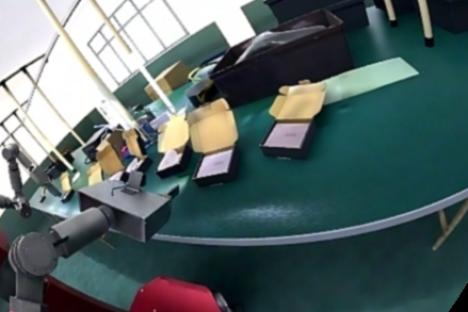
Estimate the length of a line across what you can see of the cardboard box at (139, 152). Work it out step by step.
Real size ≈ 17.7 cm
Edge pixels: (129, 128), (147, 170)
Size in pixels = √((147 - 129)² + (170 - 128)²) = 46 px
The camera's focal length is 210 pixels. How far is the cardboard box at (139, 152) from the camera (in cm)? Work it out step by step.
Depth = focal length × real size / size in pixels = 210 × 17.7 / 46 = 80.8 cm
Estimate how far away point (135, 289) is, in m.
1.150
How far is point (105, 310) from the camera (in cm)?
39.8
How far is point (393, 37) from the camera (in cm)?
46.6
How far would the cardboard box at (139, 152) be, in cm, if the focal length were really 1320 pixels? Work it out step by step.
Depth = focal length × real size / size in pixels = 1320 × 17.7 / 46 = 507.9 cm
